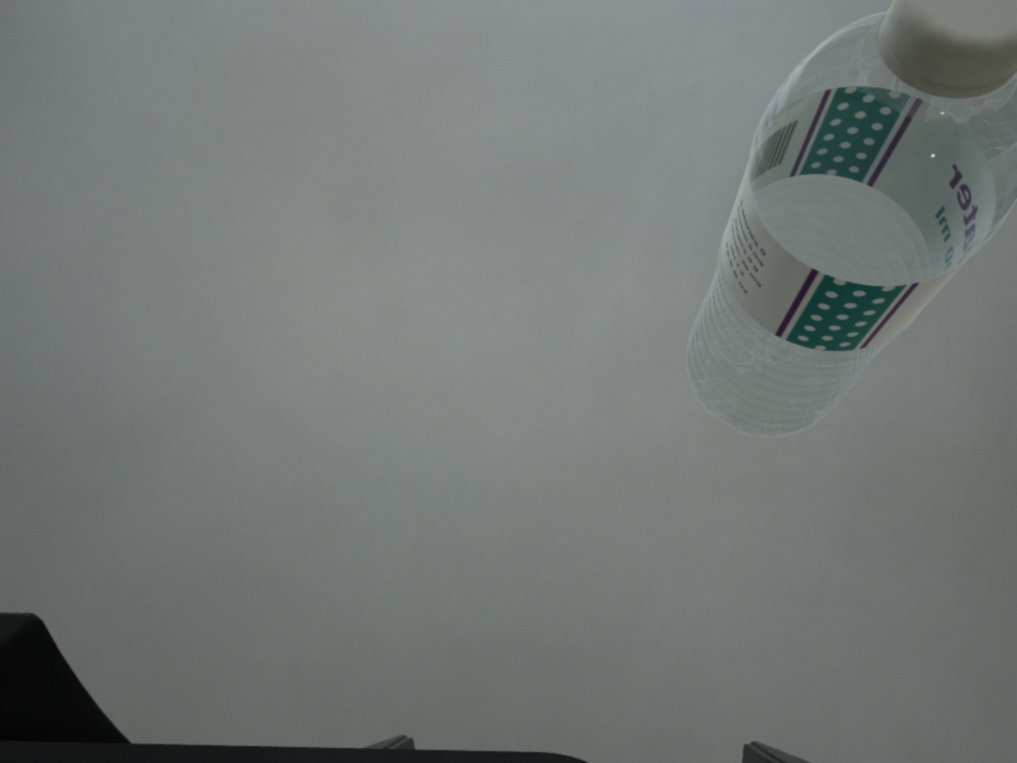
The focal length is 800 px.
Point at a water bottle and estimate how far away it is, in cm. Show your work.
Pixel: (855, 244)
Edge pixels: (740, 186), (945, 284)
Apparent size = √((945 − 740)² + (284 − 186)²) = 227 px
Real size ≈ 5.8 cm
Distance from the camera = focal length × real size ÷ apparent size = 800 × 5.8 ÷ 227 = 20.4 cm
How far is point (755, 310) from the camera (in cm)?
23.8
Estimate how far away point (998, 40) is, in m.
0.15
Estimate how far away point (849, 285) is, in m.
0.20
